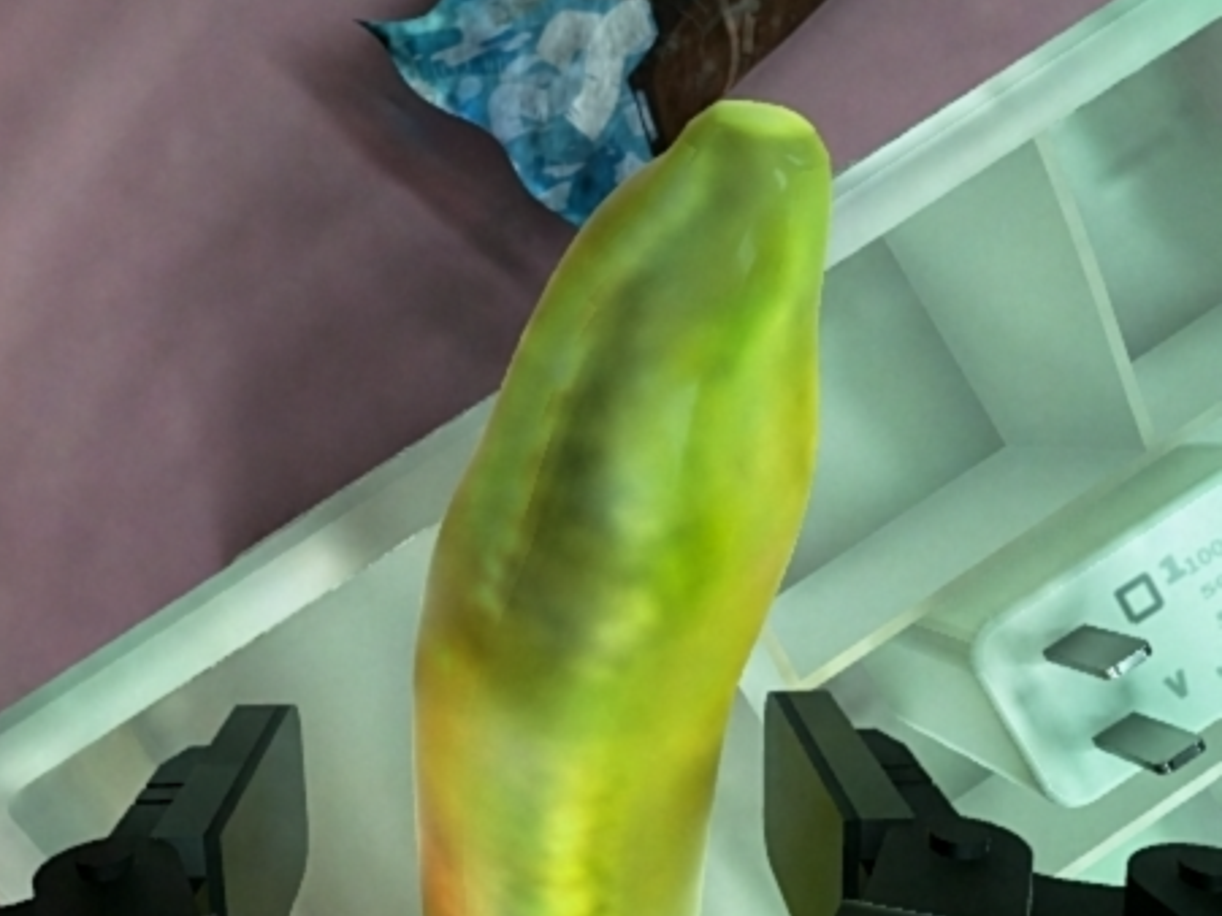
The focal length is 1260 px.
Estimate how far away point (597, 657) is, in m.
0.117
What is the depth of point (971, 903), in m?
0.098
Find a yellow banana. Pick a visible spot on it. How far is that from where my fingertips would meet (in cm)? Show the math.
Where the fingertips would meet: at (534, 781), depth ≈ 15.1 cm
Yellow banana: at (600, 624), depth ≈ 11.4 cm
Forward = object depth − fingertip depth = 11.4 − 15.1 = -3.7 cm
Right of the fingertips ≈ 0.6 cm
Down from the fingertips ≈ -2.2 cm
Distance = √(forward² + right² + down²) = √((-3.7)² + 0.6² + (-2.2)²) = 4.3 cm
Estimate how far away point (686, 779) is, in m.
0.138
